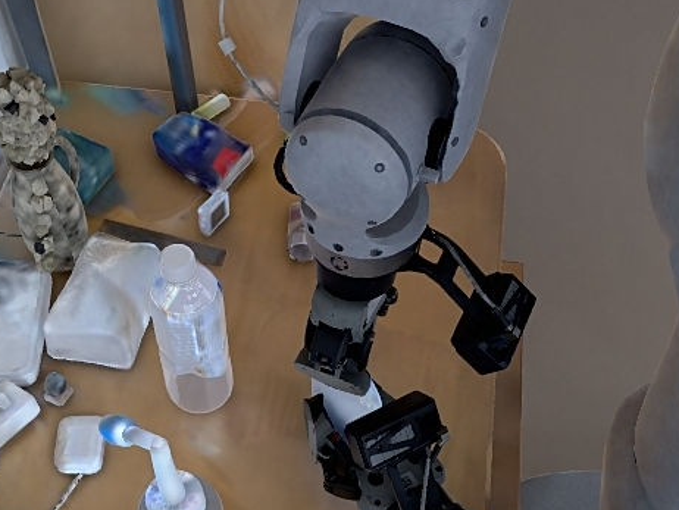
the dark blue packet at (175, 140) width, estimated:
7.6 centimetres
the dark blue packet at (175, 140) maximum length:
10.8 centimetres
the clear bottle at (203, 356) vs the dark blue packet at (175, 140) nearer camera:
The clear bottle
